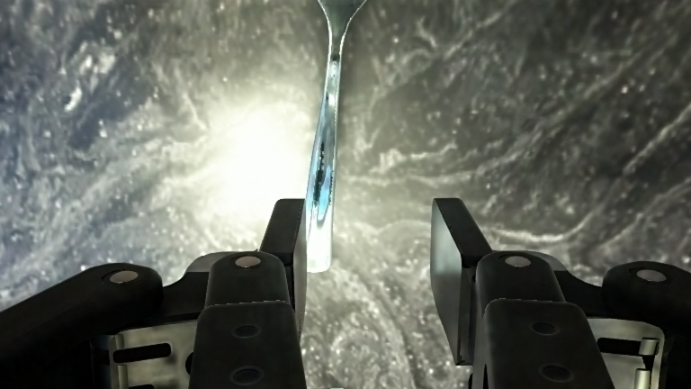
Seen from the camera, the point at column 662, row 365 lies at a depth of 94 mm.
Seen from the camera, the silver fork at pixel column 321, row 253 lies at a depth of 290 mm.
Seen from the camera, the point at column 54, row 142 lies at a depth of 261 mm.
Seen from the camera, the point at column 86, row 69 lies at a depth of 243 mm.
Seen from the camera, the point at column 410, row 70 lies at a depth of 244 mm.
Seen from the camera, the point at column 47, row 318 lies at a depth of 83 mm.
